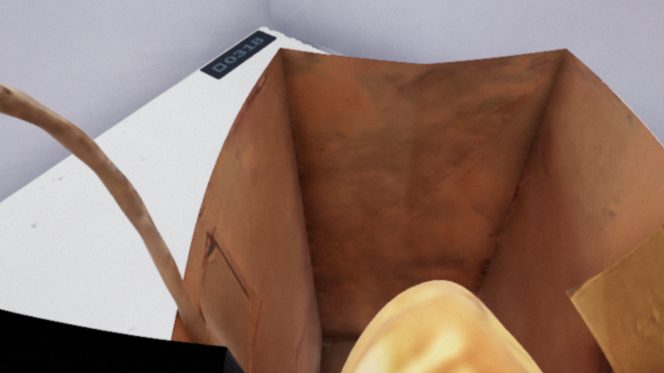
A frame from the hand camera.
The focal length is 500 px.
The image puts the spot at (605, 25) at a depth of 48.3 centimeters.
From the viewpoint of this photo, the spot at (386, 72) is 19.5 centimeters away.
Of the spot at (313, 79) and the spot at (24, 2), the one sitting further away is the spot at (24, 2).
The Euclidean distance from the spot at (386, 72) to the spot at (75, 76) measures 48.4 centimeters.
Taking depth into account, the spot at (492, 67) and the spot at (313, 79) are 7.1 centimeters apart.
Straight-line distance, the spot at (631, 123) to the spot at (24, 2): 53.3 centimeters.
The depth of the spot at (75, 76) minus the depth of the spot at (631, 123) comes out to 40.2 centimeters.
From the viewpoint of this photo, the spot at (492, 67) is 19.3 centimeters away.
